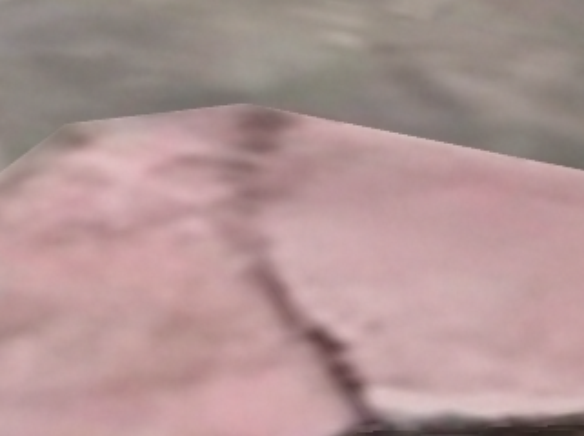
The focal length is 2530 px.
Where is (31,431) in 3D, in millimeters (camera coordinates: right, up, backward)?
(-24, -20, -232)

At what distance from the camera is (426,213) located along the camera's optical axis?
27.3cm

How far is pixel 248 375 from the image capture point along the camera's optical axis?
24.3 centimetres

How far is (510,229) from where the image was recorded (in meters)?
0.27

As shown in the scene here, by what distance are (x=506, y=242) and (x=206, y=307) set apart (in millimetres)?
36

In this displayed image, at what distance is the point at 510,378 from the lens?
24.6 cm

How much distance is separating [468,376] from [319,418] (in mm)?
17

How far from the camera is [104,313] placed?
25.1cm

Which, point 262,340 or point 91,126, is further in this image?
point 91,126

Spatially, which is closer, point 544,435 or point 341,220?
point 544,435

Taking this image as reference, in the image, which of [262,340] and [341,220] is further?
[341,220]

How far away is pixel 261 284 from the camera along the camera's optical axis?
0.26 m

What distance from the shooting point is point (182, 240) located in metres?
0.26

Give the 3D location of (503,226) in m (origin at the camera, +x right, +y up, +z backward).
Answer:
(0.023, -0.001, -0.272)

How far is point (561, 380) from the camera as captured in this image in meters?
0.25

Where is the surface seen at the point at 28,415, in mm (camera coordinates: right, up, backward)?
(-24, -18, -234)

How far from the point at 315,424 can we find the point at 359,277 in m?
0.03

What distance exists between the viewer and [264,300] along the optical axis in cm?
25.5
